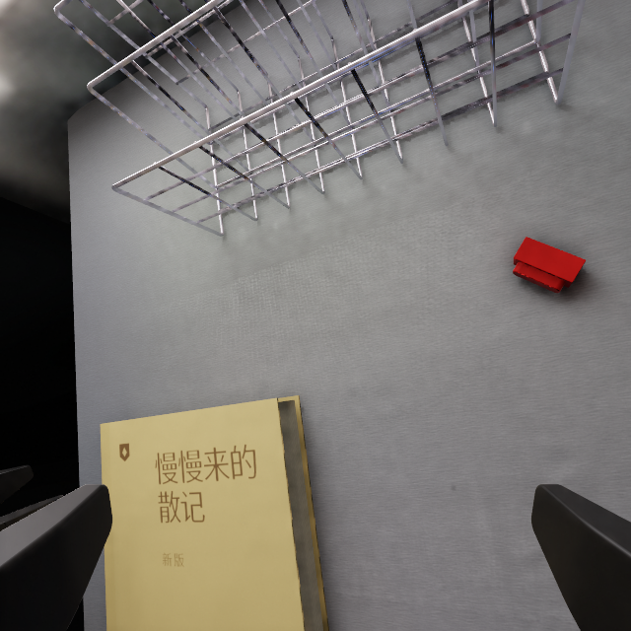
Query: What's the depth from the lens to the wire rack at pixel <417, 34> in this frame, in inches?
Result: Approx. 6.4 in
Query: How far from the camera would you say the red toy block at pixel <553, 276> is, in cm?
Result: Approx. 21.2 cm
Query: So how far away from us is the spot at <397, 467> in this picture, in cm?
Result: Approx. 24.6 cm
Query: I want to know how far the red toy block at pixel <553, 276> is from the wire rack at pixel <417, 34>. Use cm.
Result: Approx. 13.4 cm
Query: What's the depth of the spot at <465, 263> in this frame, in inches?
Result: Approx. 9.6 in
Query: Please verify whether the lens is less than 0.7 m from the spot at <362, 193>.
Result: Yes
